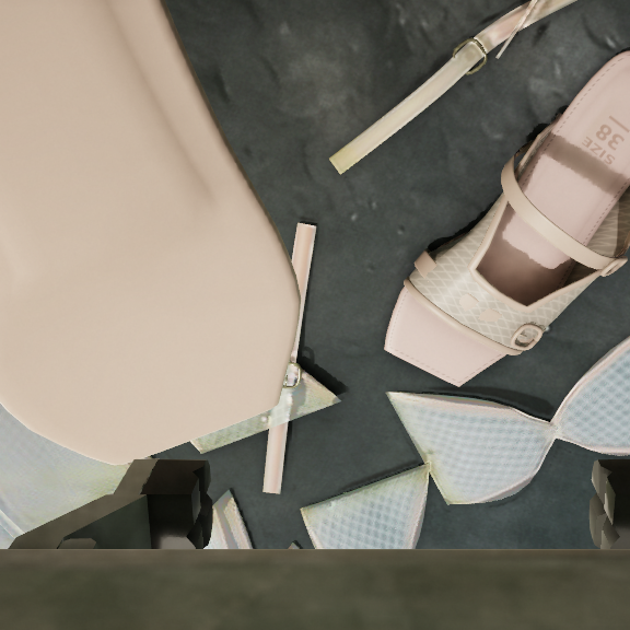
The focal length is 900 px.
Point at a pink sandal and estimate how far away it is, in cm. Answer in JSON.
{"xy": [474, 307], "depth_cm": 56.7}
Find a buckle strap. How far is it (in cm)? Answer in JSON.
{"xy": [475, 44], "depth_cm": 55.3}
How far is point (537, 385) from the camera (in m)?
0.624
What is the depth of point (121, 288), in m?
0.241
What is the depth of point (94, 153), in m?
0.199
